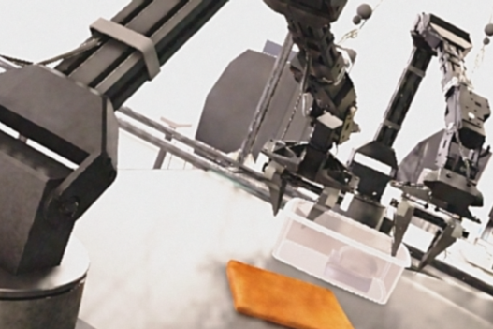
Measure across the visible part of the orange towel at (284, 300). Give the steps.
Actual size: about 15.6 cm
Edge pixels: (229, 283), (348, 320)
Size in the image = sqrt((348 - 229)^2 + (320 - 283)^2) = 125 px
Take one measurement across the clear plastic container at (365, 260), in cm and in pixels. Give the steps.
Actual size: about 18.8 cm
Edge pixels: (282, 225), (399, 276)
Size in the image = sqrt((399 - 282)^2 + (276 - 225)^2) = 128 px
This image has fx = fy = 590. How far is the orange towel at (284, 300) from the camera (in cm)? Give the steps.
Distance = focal length * actual size / size in the image = 590 * 15.6 / 125 = 73.6 cm
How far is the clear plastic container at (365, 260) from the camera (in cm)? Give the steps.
Distance = focal length * actual size / size in the image = 590 * 18.8 / 128 = 86.7 cm
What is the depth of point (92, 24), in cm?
36.6
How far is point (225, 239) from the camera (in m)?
0.866
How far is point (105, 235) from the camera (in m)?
0.689
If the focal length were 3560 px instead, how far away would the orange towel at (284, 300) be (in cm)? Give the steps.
Distance = focal length * actual size / size in the image = 3560 * 15.6 / 125 = 444.3 cm
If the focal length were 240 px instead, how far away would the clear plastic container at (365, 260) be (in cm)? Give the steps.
Distance = focal length * actual size / size in the image = 240 * 18.8 / 128 = 35.2 cm
